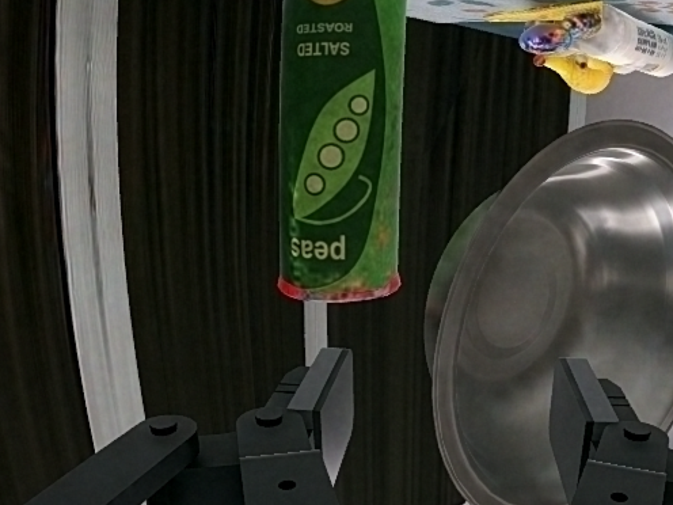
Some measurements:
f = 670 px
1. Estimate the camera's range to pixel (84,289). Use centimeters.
62.0 cm
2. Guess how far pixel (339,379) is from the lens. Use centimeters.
14.2 cm
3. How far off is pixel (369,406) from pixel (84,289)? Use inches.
26.2 in
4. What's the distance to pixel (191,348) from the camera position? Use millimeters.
802 mm
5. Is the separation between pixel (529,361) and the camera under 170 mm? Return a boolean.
false
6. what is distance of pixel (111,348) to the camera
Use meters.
0.640 m
